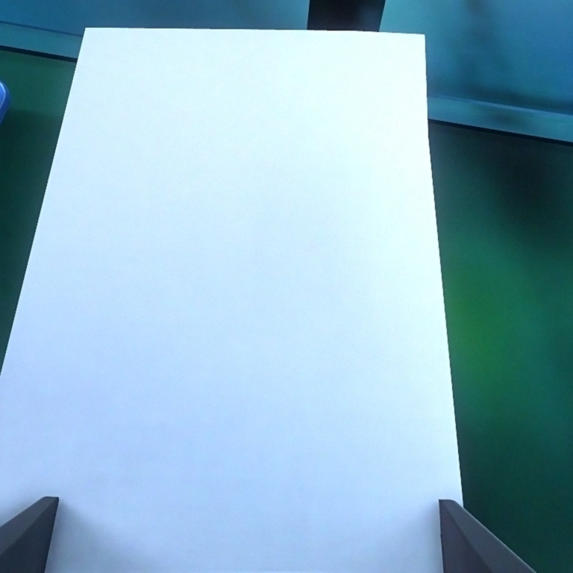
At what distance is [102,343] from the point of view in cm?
11.8

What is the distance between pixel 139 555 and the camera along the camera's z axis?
0.101 metres

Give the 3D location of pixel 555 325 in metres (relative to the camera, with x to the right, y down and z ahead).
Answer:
(0.217, 0.032, 0.510)

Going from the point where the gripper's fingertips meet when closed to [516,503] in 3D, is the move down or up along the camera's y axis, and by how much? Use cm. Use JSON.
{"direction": "down", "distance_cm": 11.1}

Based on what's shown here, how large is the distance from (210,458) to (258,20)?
2.044ft

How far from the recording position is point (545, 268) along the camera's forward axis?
534mm

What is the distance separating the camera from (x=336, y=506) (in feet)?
0.342

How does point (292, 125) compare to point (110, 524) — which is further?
point (292, 125)

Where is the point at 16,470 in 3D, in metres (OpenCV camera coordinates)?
(-0.046, 0.031, 0.107)

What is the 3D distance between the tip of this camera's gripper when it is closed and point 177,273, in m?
0.049

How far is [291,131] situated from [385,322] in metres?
0.050

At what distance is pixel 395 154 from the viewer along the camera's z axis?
13.8cm

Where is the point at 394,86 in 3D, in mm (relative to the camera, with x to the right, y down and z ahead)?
(25, -47, 147)

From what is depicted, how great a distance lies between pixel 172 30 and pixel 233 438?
0.102 m

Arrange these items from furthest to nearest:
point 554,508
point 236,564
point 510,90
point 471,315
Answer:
point 510,90, point 471,315, point 554,508, point 236,564

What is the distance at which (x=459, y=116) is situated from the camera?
60.5 cm

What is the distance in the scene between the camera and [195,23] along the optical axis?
25.43 inches

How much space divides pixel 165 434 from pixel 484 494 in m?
0.391

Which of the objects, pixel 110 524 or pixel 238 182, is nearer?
pixel 110 524

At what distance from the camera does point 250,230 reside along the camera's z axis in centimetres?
12.9

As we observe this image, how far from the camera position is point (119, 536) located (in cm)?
10.2

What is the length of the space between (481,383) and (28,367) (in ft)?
1.384

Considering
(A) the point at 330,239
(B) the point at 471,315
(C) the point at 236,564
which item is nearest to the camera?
(C) the point at 236,564

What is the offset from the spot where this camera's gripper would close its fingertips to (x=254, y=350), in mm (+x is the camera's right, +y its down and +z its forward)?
(1, -30, 7)

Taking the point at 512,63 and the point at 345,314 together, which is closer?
the point at 345,314

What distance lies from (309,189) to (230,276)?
0.085 feet

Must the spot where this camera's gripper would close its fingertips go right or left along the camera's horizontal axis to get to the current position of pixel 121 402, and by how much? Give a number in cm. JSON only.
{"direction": "left", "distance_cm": 2.3}
